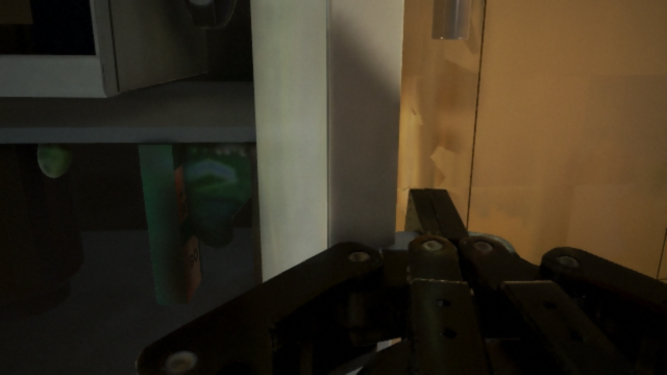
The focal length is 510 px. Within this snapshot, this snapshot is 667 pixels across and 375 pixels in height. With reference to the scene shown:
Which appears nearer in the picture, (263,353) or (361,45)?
(263,353)

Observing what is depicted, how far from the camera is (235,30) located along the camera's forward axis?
1031mm

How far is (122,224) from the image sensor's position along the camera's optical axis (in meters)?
1.14

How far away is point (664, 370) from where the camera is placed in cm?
11.0

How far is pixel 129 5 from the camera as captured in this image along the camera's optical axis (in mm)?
563

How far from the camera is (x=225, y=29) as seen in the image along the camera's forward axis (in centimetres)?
102.9

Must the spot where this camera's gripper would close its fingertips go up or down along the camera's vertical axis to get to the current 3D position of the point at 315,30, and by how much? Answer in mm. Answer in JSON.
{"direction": "up", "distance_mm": 50}

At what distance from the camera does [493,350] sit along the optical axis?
0.302 ft

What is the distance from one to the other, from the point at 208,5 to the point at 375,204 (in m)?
0.52

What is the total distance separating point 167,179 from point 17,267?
0.23 m

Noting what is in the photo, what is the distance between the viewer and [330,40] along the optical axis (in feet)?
0.38

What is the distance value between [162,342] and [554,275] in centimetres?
8.4

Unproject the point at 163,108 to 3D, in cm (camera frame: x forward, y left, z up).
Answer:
(70.0, 23.2, 10.7)

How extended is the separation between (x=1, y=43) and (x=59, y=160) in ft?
0.48

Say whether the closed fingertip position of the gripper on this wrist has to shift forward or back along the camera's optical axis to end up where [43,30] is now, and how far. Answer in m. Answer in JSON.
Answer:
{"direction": "forward", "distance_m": 0.313}

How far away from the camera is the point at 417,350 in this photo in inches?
3.22

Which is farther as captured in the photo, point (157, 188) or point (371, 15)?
point (157, 188)

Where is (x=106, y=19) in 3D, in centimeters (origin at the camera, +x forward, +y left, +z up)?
(50.0, 22.1, 16.4)

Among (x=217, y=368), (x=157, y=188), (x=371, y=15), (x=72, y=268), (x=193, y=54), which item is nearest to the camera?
(x=217, y=368)

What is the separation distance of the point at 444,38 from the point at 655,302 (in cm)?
9.7

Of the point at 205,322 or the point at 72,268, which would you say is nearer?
the point at 205,322

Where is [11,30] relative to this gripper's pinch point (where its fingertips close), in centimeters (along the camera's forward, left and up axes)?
(31.3, 33.2, 15.7)

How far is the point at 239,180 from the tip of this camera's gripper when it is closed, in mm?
484

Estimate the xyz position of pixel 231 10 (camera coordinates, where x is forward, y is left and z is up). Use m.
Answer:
(0.623, 0.123, 0.214)

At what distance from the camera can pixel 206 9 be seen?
0.58 metres

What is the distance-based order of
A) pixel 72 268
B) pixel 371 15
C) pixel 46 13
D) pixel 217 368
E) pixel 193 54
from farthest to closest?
1. pixel 193 54
2. pixel 72 268
3. pixel 46 13
4. pixel 371 15
5. pixel 217 368

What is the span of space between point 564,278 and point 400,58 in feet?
0.20
